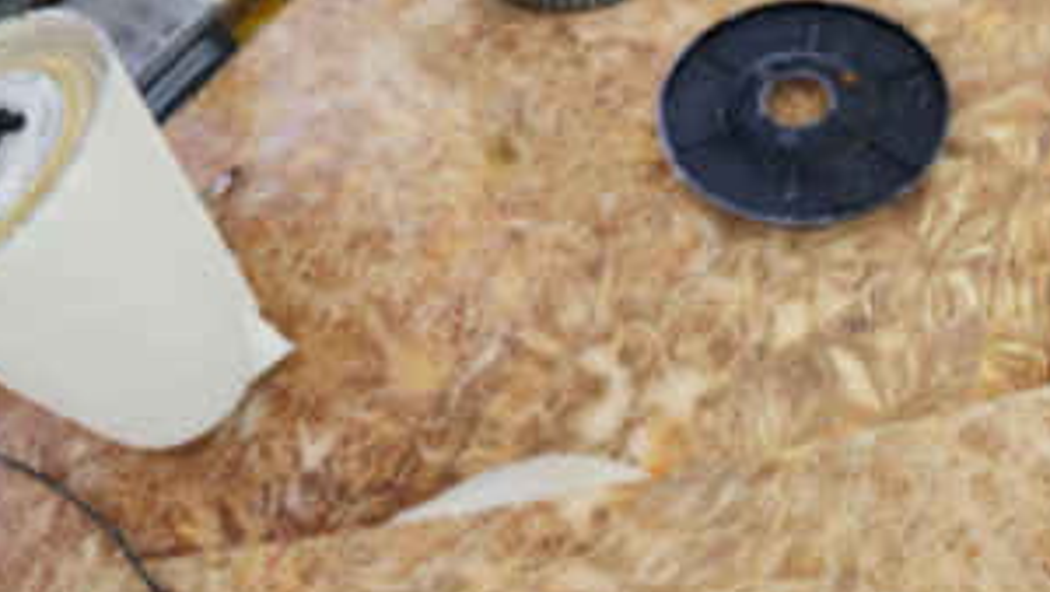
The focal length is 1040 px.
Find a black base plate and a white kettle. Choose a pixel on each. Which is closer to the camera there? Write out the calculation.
Black base plate: pixel (873, 141), depth: about 52.7 cm
White kettle: pixel (89, 222), depth: about 39.0 cm
Comparison: 39.0 < 52.7
Answer: white kettle
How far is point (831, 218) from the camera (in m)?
0.51
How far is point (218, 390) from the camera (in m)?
0.52
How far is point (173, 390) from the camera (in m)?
0.49
